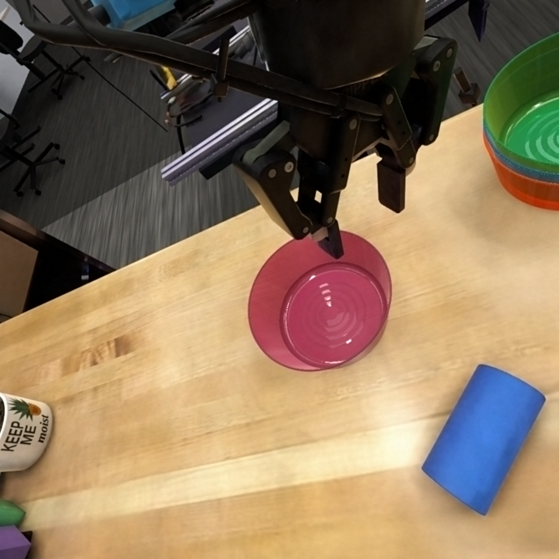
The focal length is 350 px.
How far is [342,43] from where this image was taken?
0.137 m

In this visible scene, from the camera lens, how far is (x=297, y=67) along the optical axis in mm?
150

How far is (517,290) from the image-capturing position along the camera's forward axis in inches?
10.18

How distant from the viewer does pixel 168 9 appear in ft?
0.627

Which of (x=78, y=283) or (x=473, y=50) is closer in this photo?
(x=78, y=283)

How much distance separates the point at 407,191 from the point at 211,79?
27.1 centimetres

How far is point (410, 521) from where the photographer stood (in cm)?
23.0

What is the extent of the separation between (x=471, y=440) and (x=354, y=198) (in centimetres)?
23.6

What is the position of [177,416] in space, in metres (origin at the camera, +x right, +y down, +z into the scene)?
(-0.099, 0.133, 0.343)

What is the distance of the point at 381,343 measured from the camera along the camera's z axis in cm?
28.6

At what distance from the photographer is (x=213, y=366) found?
1.147 ft

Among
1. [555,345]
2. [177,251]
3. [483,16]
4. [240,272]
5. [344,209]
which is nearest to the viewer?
[555,345]

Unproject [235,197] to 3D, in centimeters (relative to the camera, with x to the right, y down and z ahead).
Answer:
(-25.0, -46.7, 201.4)

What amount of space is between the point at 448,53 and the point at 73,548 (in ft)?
1.614

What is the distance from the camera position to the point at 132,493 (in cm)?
32.9

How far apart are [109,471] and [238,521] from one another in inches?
6.09

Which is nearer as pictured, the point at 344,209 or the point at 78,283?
the point at 344,209

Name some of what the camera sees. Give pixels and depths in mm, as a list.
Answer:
- blue cylinder block (468, 452): 200 mm
- white round container (23, 434): 381 mm
- orange bowl (512, 180): 259 mm
- pink bowl (321, 338): 307 mm
